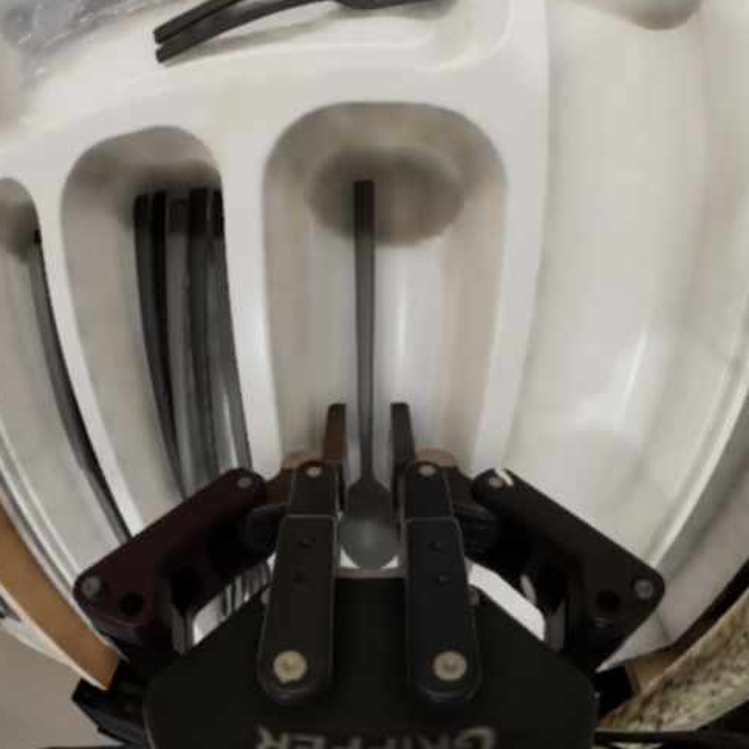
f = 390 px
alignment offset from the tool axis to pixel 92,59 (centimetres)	10 to the left, 15 up
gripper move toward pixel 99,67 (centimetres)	10 to the left, 15 up, 1 forward
